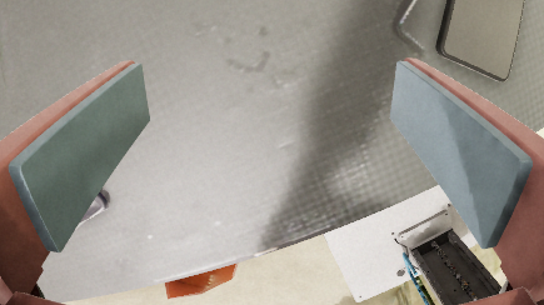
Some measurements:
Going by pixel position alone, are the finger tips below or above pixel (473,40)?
Below
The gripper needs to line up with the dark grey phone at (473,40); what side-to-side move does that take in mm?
Right by 154 mm
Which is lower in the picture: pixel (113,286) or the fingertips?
Pixel (113,286)
